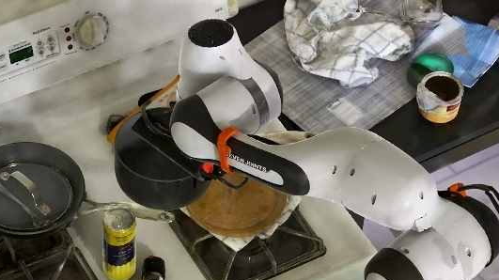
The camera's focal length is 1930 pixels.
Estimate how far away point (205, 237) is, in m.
3.335
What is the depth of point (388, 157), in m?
2.654
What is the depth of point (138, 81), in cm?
358.1
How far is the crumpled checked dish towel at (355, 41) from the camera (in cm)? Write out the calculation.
Real size ~ 25.6 cm
Opposite edges: (287, 41), (414, 41)
Size in pixels = 414 - 287 = 127 px
Depth = focal length * real size / size in pixels = 1930 * 25.6 / 127 = 389.0 cm
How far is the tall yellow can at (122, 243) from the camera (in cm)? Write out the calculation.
Real size ~ 5.6 cm
Opposite edges: (102, 243), (136, 243)
Size in pixels = 136 - 102 = 34 px
Depth = focal length * real size / size in pixels = 1930 * 5.6 / 34 = 317.9 cm
